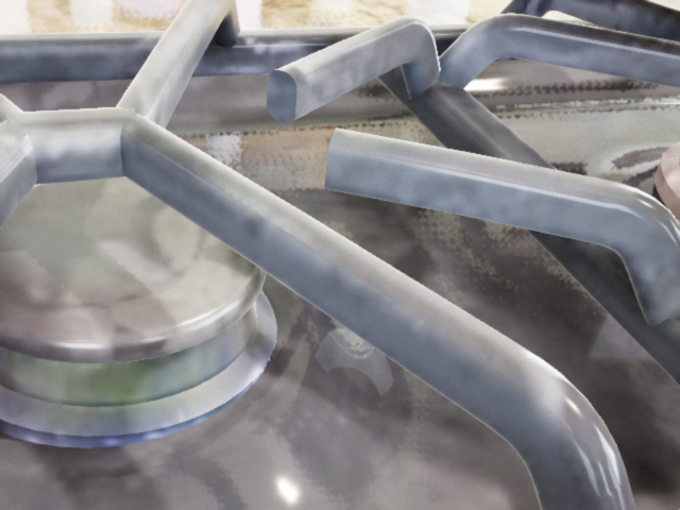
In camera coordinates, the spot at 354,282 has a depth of 11.5 centimeters.
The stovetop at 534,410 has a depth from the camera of 9.9 centimeters.
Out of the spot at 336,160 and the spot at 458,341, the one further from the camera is the spot at 336,160.
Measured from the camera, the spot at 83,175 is 14.8 centimeters away.
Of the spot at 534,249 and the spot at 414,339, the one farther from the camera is the spot at 534,249.
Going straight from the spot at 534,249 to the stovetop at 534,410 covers 15.4 centimeters.
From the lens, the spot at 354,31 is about 27.2 centimeters away.
